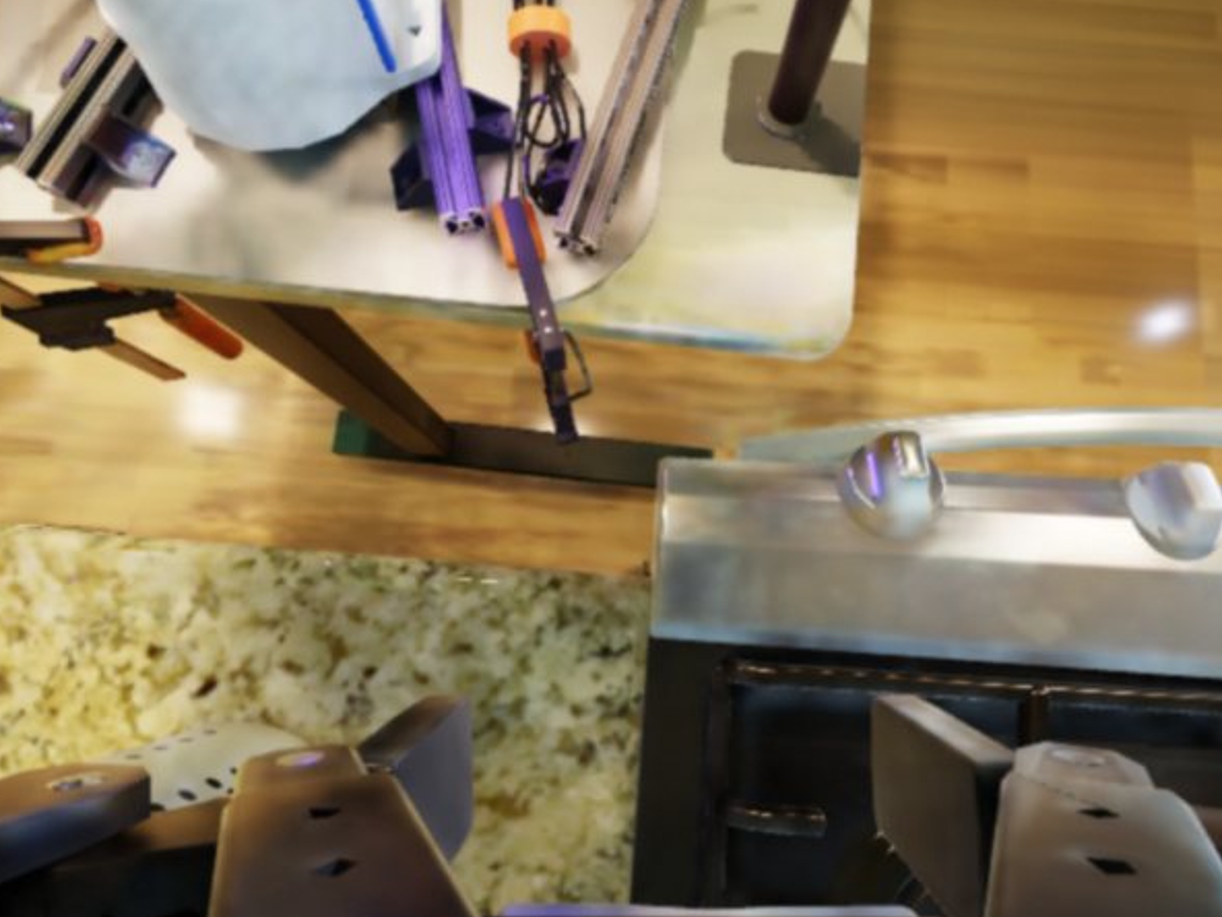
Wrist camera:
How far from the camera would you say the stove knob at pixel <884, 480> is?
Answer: Approx. 32 cm.
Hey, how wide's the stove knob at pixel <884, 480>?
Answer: Approx. 5 cm.
